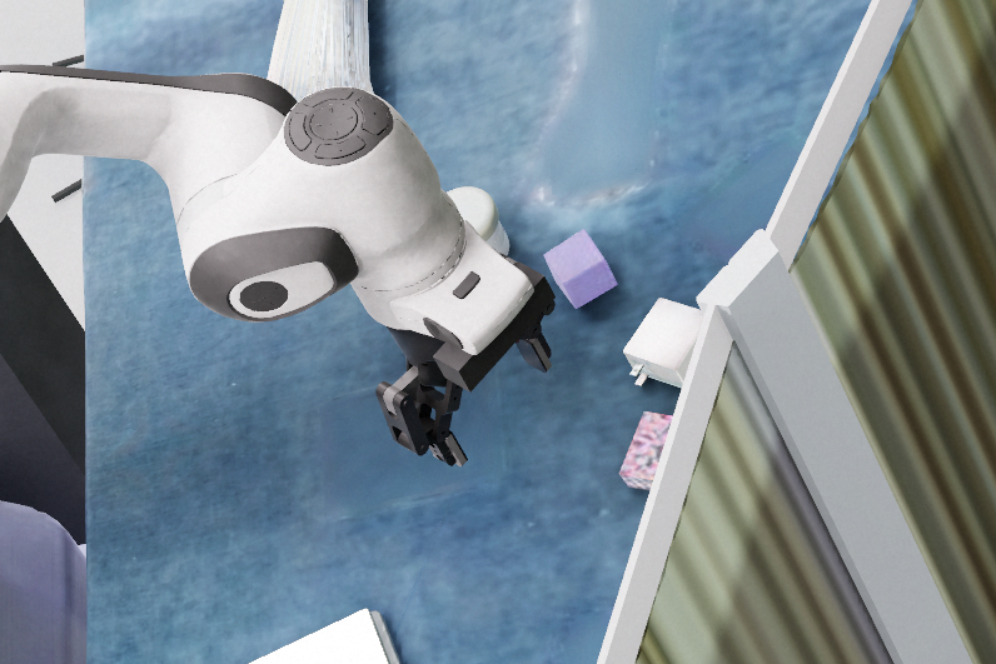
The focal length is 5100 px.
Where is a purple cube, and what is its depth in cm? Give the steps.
Location: (591, 280)
Edge pixels: (563, 241), (596, 297)
Apparent size = sqrt((596 - 563)^2 + (297 - 241)^2) = 65 px
True size: about 4.9 cm
Depth = focal length * true size / apparent size = 5100 * 4.9 / 65 = 384.5 cm
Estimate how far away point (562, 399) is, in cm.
378.8
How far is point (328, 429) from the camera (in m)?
3.84
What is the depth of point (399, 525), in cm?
376.7
